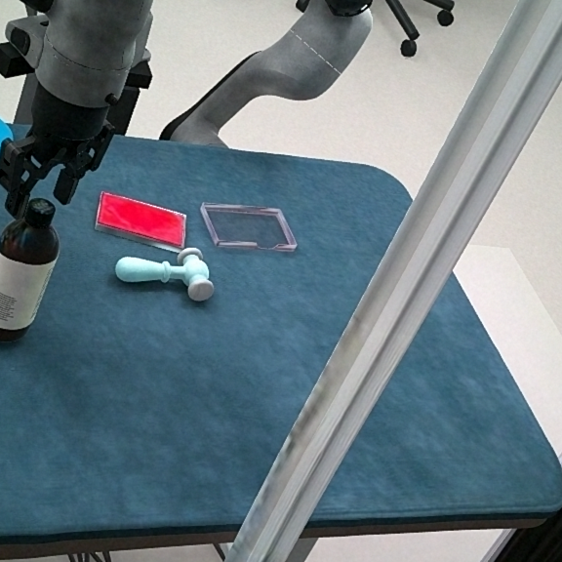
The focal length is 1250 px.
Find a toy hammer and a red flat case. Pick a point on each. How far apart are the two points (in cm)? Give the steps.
Toy hammer: pixel (198, 281), depth ≈ 162.1 cm
Red flat case: pixel (158, 228), depth ≈ 171.0 cm
Offset across the image ≈ 9.7 cm
Depth offset = 171.0 − 162.1 = 8.9 cm
Total distance = √(offset across the image² + depth offset²) = √(9.7² + 8.9²) = 13.2 cm
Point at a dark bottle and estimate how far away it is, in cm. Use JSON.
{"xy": [25, 278], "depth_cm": 138.5}
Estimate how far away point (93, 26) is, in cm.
118.1
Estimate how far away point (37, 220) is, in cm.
135.6
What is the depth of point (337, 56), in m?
1.987
